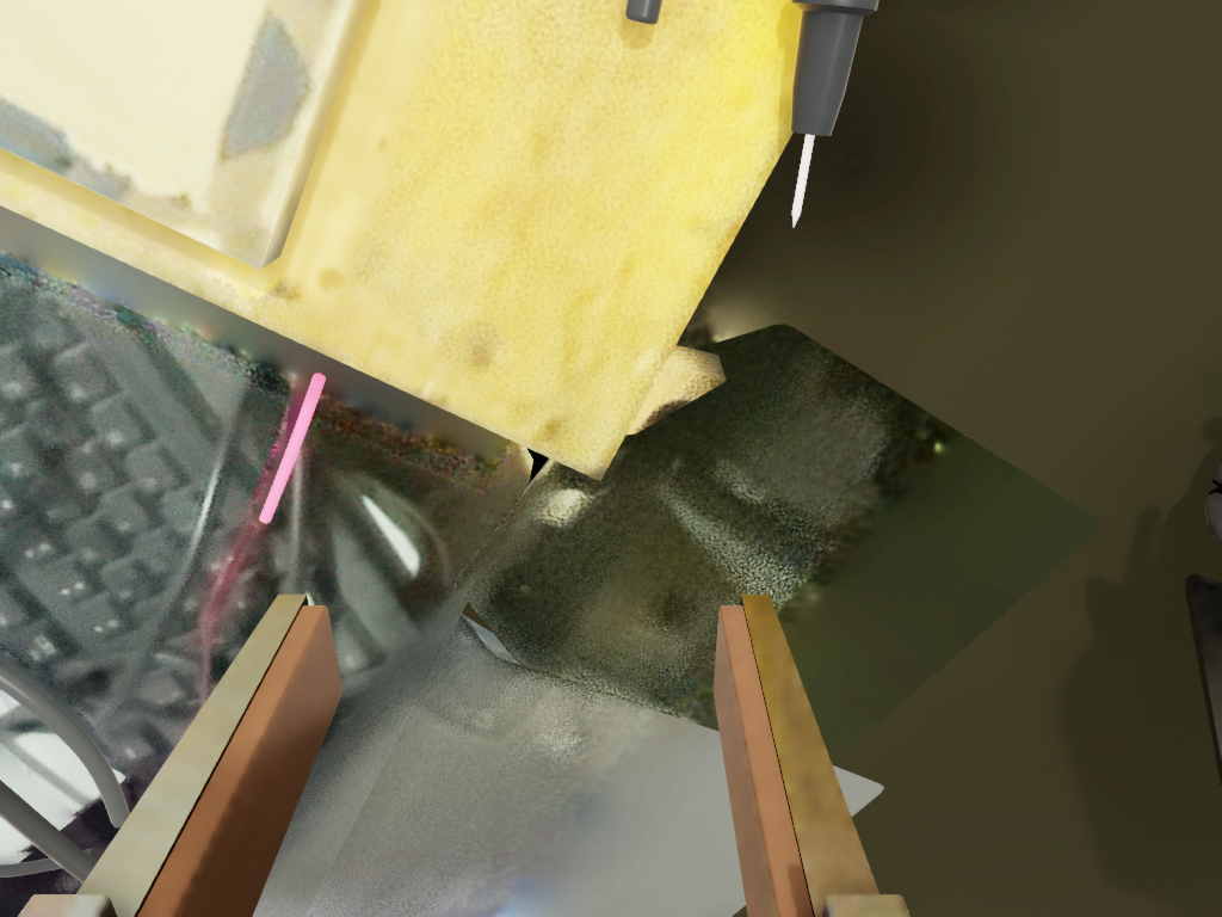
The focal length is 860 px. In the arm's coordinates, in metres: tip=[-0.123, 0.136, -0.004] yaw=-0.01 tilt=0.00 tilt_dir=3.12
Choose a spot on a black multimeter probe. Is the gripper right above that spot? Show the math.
Black multimeter probe: pixel (838, 37)
Where the gripper would land: (558, 416)
Error right in the image ~ 0.048 m
Error up in the image ~ 0.073 m
Image right, in the arm's axes = (cos(yaw), sin(yaw)) = (cos(-0.01), sin(-0.01)) = (1.000, -0.010)
Image up, in the arm's axes = (-sin(yaw), cos(yaw)) = (0.010, 1.000)
Move = error right * image right + error up * image up = 0.048 * (1.000, -0.010) + 0.073 * (0.010, 1.000) = (0.049, 0.073) m
Goal = tip + move = (-0.123, 0.136) + (0.049, 0.073) = (-0.074, 0.209) m
Distance to move = sqrt(0.049**2 + 0.073**2) = 0.088 m
Lined up (within 0.02 m)? 0.088 >= 0.02, so no
